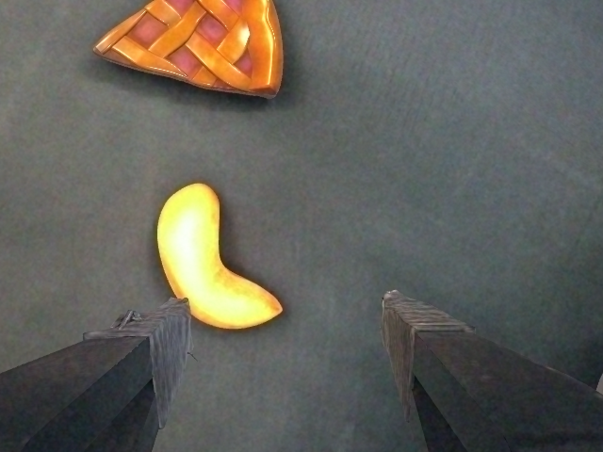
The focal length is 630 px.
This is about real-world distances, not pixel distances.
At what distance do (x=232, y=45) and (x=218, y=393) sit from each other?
14.2 cm

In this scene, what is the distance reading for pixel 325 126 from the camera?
10.49 inches

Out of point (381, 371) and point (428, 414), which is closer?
point (428, 414)

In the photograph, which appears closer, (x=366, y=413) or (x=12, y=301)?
(x=12, y=301)

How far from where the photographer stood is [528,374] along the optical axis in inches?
3.94

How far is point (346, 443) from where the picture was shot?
27.6cm

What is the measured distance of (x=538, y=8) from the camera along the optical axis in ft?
0.906

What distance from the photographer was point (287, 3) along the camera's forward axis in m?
0.261

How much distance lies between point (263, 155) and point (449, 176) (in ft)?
0.268

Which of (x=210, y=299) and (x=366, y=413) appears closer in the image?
(x=210, y=299)

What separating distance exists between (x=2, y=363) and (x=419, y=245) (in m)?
0.179

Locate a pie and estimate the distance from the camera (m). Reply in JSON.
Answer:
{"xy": [184, 34], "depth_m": 0.240}

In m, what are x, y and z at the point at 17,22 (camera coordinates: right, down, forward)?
(-0.111, -0.079, 0.247)

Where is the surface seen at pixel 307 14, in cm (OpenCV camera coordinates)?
(0.3, -8.8, 26.3)

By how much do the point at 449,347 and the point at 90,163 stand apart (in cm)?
18.5

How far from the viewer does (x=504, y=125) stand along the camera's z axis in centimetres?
27.7

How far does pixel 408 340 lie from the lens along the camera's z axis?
12.9 cm

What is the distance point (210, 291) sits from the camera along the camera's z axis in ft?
0.793
